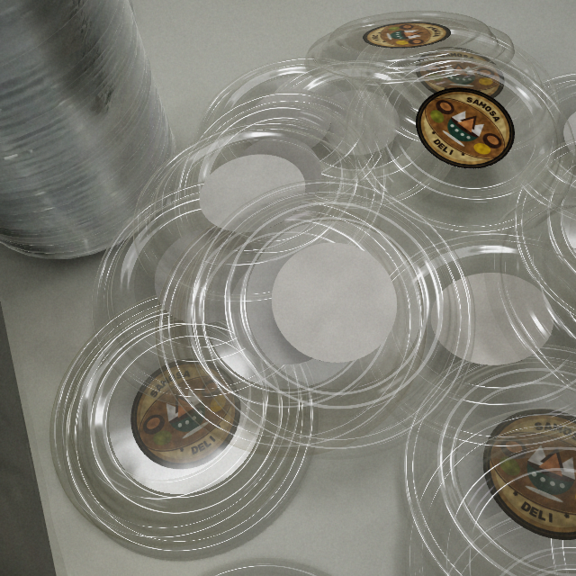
Operator: the camera and the clear lid seen at x=111, y=463 more than 15 centimetres apart? True or false?
Robot: True
Operator: Of the surface at x=11, y=67 and the surface at x=66, y=148, which lies nearer to the camera?
Robot: The surface at x=11, y=67
Operator: Is the surface at x=449, y=112 nearer than 26 centimetres to the camera or not? True or false?
Robot: False
Operator: Tell me which of the surface at x=331, y=315 and the surface at x=12, y=48 sits nearer to the lens.
Robot: The surface at x=12, y=48
